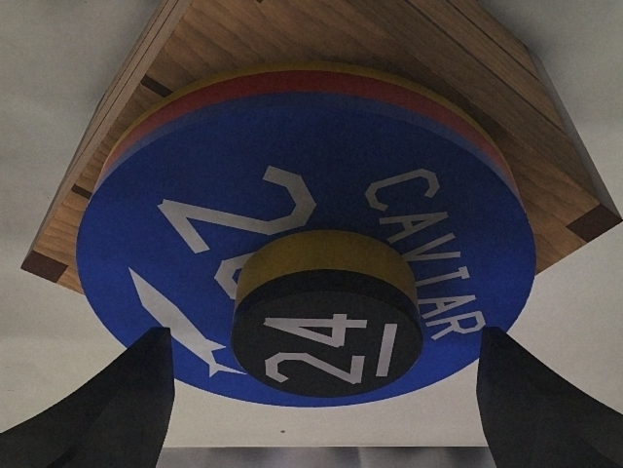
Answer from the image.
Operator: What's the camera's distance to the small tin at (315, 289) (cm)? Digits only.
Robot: 13.8
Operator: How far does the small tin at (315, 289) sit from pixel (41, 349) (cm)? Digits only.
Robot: 32.5
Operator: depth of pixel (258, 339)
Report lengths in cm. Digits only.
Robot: 15.2
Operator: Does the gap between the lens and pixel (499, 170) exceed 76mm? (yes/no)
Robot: Yes
